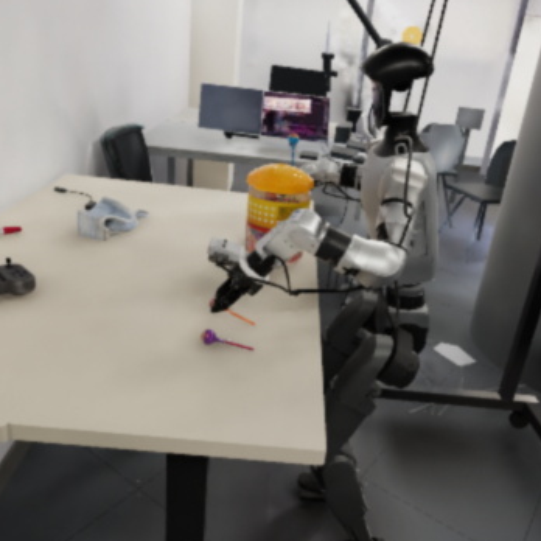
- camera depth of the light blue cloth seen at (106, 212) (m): 1.414
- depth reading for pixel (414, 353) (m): 1.150
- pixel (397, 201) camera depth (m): 0.911
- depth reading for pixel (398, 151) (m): 1.022
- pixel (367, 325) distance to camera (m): 1.332
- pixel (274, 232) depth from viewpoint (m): 0.902
